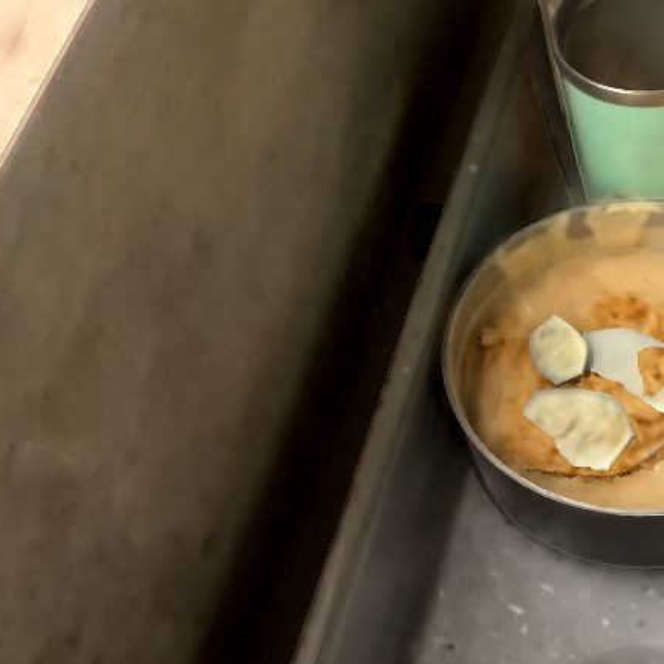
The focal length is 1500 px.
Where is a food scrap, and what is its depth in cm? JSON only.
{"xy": [554, 340], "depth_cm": 69.4}
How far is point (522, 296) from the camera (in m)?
0.733
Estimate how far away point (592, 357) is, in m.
0.686
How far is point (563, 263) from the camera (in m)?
0.737
